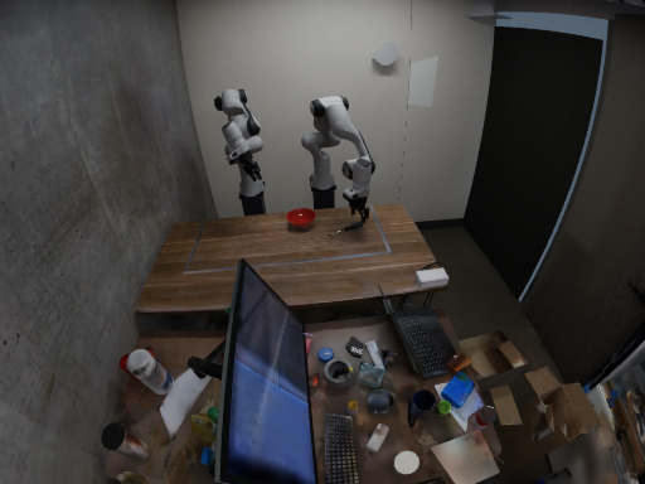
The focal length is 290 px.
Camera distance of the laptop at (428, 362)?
About 104.6cm.
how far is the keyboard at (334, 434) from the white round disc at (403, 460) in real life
About 25.1cm.
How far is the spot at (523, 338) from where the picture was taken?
About 188.9cm.
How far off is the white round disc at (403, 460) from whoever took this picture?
About 70.0cm.
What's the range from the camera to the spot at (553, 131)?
About 151.7cm.
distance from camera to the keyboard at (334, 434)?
About 83.7cm.
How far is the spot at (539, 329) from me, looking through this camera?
About 181.7cm.
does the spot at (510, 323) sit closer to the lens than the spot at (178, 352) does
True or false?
False.
